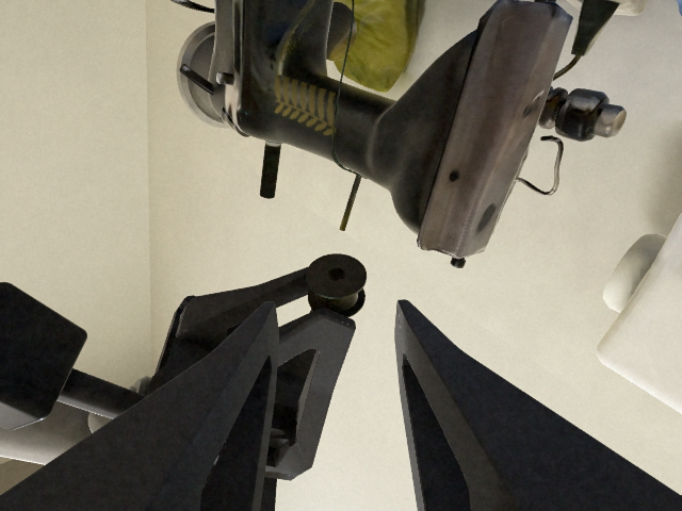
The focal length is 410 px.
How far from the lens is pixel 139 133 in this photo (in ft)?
5.224

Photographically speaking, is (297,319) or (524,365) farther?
(524,365)

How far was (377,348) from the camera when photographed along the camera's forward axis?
2.544ft

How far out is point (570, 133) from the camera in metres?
0.216

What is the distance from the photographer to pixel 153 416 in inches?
2.41

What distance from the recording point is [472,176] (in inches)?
8.62

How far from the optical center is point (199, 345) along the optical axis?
18.5cm

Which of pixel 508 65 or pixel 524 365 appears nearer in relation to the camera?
pixel 508 65

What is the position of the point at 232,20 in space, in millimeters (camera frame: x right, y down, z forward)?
(-87, -190, 335)

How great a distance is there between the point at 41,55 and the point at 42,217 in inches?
21.85

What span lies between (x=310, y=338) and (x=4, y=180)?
1.712 meters

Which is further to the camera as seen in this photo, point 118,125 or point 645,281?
point 118,125

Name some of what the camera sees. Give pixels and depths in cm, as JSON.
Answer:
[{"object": "black sewing machine", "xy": [457, 132], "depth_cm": 20.8}, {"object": "metal bobbin", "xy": [339, 285], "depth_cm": 13.5}]

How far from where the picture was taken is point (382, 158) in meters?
0.245

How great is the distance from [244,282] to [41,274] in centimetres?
99.5

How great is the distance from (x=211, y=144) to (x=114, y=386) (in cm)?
110.3

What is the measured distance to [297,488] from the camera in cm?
110.8

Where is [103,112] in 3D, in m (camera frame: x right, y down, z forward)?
(-0.850, -0.514, 1.487)
